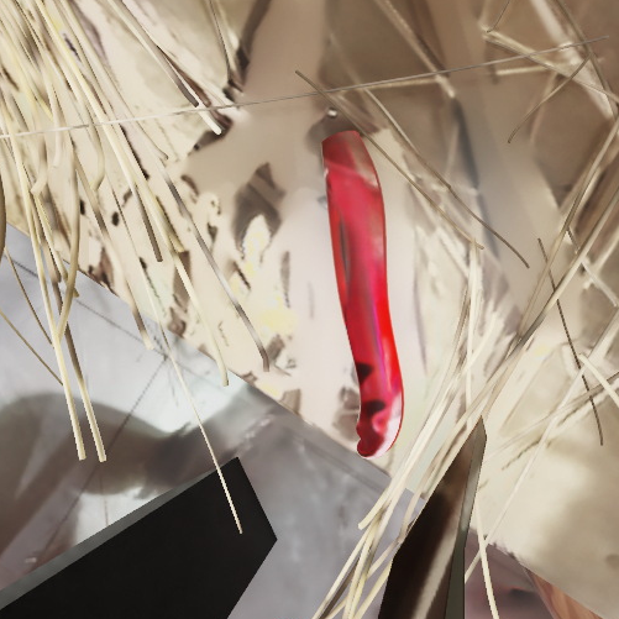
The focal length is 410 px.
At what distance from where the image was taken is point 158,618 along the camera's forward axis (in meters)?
0.344

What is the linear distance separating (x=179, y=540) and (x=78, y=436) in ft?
0.964

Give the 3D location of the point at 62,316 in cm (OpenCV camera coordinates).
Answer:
(-9.5, 0.7, 20.1)

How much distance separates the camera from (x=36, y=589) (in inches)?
11.22

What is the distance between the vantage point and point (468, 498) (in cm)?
10.7

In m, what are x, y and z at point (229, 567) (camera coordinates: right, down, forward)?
(-0.072, 0.289, 0.452)

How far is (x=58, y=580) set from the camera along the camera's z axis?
0.299m

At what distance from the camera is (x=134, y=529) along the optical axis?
37.5 centimetres

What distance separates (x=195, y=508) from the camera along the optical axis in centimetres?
46.0

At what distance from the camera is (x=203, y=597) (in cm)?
39.6

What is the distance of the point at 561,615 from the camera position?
0.336 metres

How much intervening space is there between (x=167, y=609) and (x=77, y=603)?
0.283ft

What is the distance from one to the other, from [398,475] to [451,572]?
0.177 feet

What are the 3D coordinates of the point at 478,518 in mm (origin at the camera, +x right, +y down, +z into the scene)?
(72, 86, 146)

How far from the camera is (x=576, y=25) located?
0.557ft
